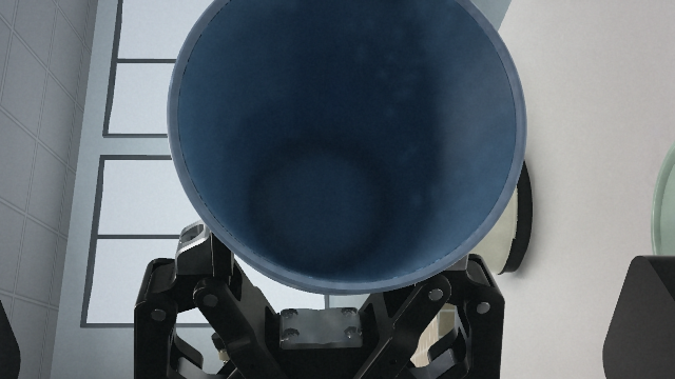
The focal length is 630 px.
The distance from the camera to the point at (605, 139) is 17.1 in.
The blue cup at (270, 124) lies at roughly 8.4 in from the camera.
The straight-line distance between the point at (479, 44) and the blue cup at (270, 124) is 3.5 in.
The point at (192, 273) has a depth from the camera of 8.5 in.
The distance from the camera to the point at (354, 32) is 6.7 in.
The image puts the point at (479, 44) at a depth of 5.7 in.
